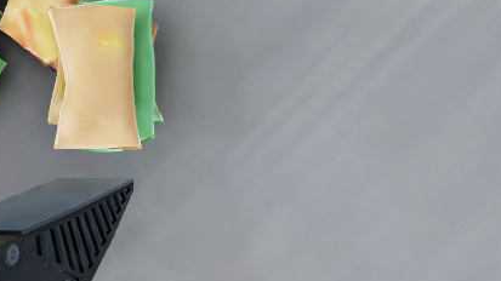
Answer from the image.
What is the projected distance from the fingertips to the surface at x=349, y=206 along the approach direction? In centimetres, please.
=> 8.5 cm
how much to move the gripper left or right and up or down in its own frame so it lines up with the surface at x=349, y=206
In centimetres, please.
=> 9.0 cm right / 6.9 cm down
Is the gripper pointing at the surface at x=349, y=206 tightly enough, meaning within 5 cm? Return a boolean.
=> false
